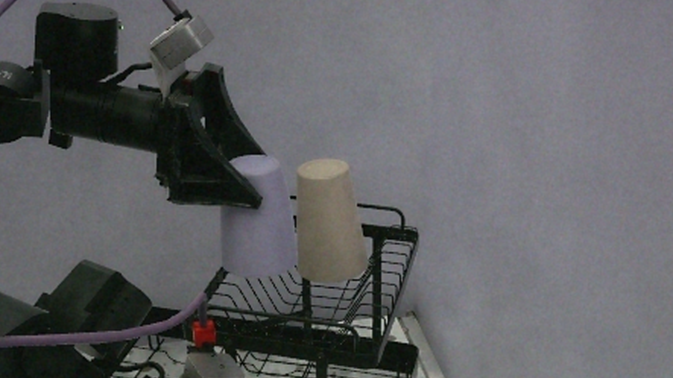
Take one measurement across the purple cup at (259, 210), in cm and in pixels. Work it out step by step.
Physical size ≈ 12.1 cm
Opposite edges: (259, 155), (259, 277)
Apparent size = 277 − 155 = 122 px
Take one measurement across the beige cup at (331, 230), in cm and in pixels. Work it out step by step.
Physical size ≈ 14.4 cm
Opposite edges: (327, 159), (334, 282)
Apparent size = √((334 − 327)² + (282 − 159)²) = 123 px
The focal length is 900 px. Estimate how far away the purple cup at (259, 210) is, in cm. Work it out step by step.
Distance from the camera = focal length × physical size / apparent size = 900 × 12.1 / 122 = 89.3 cm
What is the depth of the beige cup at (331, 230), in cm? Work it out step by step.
Distance from the camera = focal length × physical size / apparent size = 900 × 14.4 / 123 = 105.4 cm
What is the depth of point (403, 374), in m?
1.27
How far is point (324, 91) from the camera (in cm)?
122.3
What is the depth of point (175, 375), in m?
1.25
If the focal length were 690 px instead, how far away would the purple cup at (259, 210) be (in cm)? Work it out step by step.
Distance from the camera = focal length × physical size / apparent size = 690 × 12.1 / 122 = 68.4 cm
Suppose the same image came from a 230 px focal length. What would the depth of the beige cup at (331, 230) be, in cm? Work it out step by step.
Distance from the camera = focal length × physical size / apparent size = 230 × 14.4 / 123 = 26.9 cm
